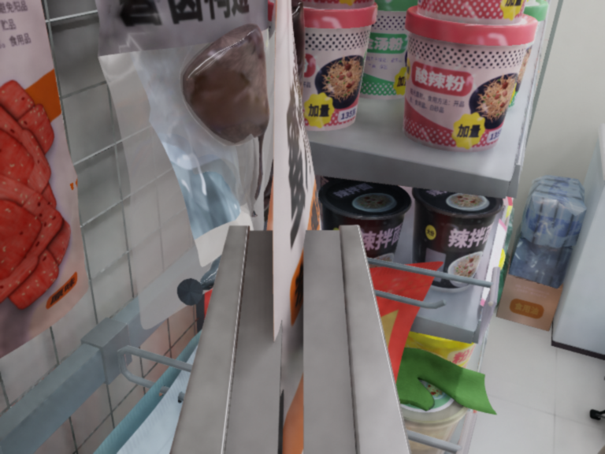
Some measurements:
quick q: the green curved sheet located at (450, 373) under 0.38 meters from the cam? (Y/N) N
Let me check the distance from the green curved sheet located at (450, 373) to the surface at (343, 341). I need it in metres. 0.668
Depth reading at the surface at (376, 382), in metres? 0.091
